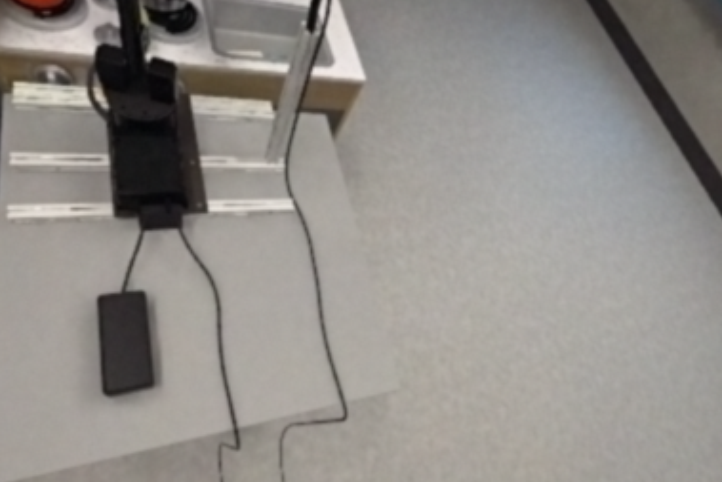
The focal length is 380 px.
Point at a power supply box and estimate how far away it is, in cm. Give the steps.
Position in the image: (119, 345)
Edges: (119, 293), (129, 394)
Span in the image = sqrt((129 - 119)**2 + (394 - 293)**2) = 101 px
Actual span ~ 12.9 cm
Depth = focal length * actual span / span in the image = 380 * 12.9 / 101 = 48.5 cm
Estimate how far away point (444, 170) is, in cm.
172.9
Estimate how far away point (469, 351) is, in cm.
141.0
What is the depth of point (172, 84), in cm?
52.0
